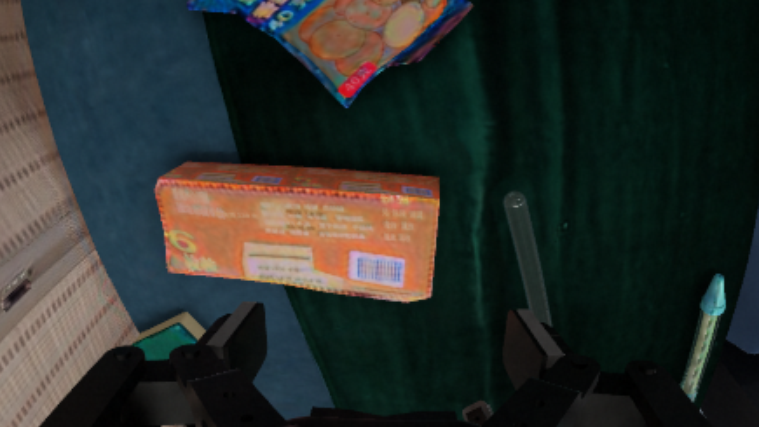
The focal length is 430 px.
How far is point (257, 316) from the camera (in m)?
0.14
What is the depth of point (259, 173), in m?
0.33
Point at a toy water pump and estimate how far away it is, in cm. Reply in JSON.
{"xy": [700, 358], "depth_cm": 40.4}
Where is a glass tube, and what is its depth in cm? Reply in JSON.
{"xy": [519, 203], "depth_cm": 33.5}
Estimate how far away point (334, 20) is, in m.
0.26
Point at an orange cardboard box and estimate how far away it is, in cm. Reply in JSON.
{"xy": [288, 210], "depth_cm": 31.1}
